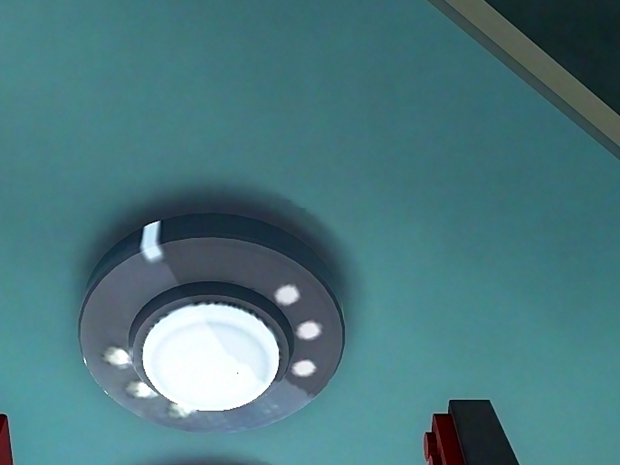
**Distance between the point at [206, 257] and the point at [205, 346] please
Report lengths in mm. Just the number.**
12

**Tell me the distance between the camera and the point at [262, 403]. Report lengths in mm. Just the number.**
150

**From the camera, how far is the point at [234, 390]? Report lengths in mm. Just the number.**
143

